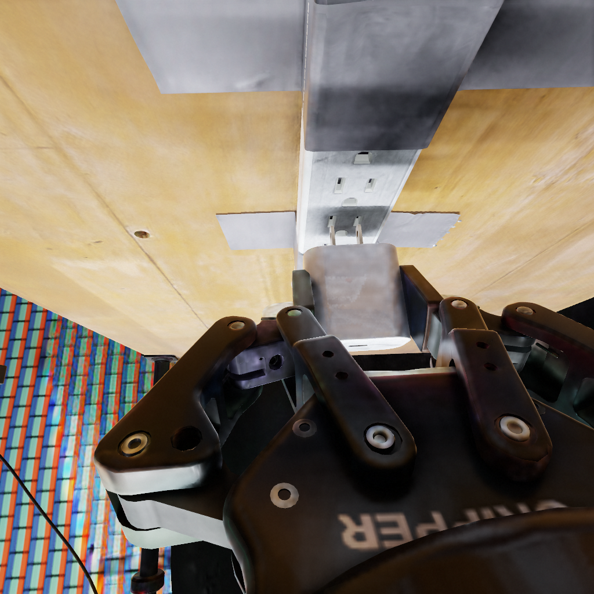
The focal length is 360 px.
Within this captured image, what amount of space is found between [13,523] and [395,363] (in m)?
0.882

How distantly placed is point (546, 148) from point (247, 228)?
0.536ft

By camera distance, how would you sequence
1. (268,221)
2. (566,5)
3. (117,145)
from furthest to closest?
1. (268,221)
2. (117,145)
3. (566,5)

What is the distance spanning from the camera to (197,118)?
0.147 m

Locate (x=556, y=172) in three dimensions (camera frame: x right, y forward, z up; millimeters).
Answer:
(136, 191, 65)

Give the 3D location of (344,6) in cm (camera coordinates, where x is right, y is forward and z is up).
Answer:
(1.1, 8.2, 6.6)

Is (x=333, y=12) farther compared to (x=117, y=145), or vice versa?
(x=117, y=145)

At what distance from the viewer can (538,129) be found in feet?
0.527

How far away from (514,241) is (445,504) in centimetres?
25.7

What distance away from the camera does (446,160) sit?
178 mm

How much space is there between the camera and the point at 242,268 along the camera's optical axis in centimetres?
29.4

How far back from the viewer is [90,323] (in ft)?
1.401

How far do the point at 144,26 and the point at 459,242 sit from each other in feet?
0.759

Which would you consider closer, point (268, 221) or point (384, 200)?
point (384, 200)

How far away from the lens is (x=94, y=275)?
293 mm

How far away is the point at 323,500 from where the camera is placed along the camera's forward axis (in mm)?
63

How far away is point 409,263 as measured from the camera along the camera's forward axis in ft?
0.982
